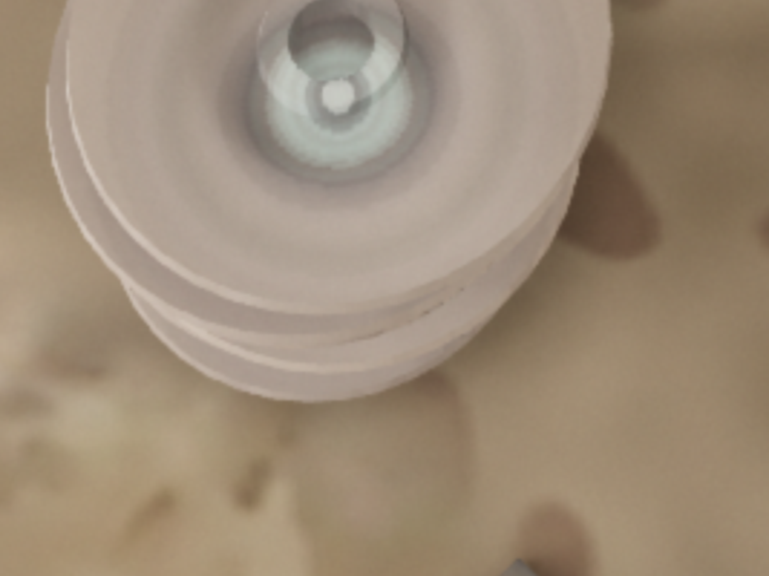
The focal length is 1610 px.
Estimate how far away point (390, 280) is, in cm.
29.2
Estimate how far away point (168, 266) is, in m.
0.302
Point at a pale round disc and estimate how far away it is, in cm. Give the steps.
Pixel: (309, 154)
Edges: (66, 47), (610, 47)
Size in pixels = 610 − 66 = 544 px
Real size ≈ 10.0 cm
Depth = focal length × real size / size in pixels = 1610 × 10.0 / 544 = 29.6 cm
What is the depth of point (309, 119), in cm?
30.1
